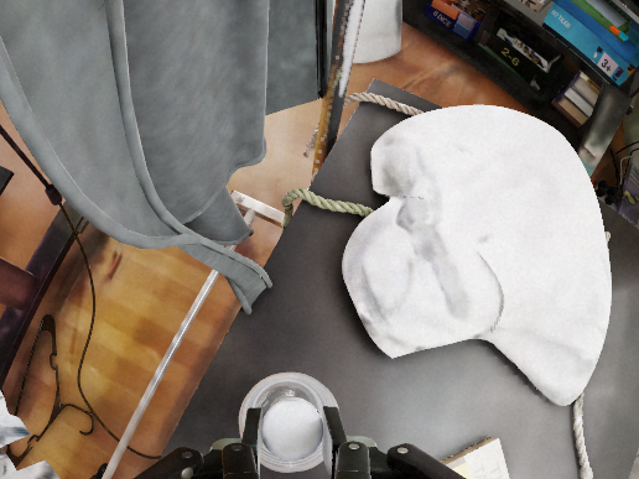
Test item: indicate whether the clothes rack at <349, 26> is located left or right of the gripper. right
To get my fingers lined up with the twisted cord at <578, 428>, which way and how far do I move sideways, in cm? 34.1 centimetres to the right
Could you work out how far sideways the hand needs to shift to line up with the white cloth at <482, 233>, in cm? 19.3 centimetres to the right
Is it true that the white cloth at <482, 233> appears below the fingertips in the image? no
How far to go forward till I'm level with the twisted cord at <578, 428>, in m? approximately 0.137 metres
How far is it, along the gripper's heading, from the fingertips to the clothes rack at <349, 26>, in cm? approximately 13.6 centimetres
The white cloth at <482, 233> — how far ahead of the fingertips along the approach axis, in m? approximately 0.178 metres
